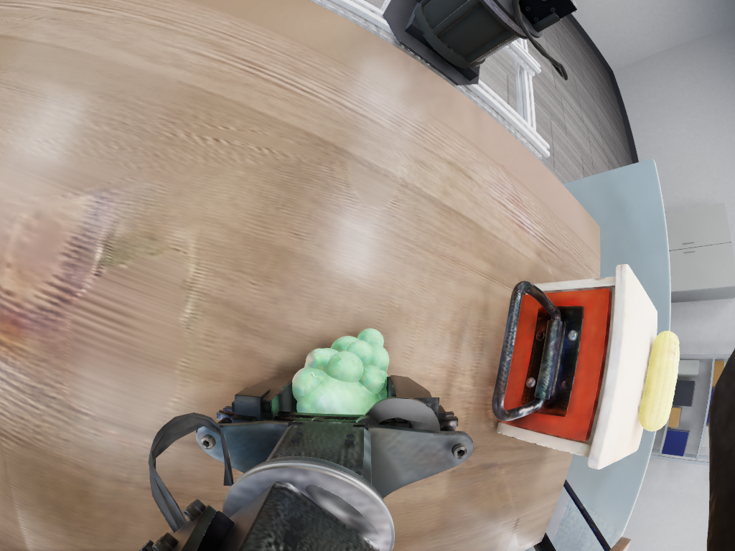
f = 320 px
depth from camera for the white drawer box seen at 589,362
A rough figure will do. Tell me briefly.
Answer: 19 centimeters or so.
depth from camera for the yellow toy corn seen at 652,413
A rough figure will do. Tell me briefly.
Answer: 18 centimeters or so.
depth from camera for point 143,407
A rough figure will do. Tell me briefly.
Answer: 13 centimeters or so.
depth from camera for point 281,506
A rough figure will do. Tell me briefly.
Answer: 5 centimeters or so.
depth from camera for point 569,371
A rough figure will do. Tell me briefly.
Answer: 20 centimeters or so.
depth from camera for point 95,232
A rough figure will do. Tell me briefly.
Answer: 12 centimeters or so.
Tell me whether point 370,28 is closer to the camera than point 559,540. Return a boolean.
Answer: true
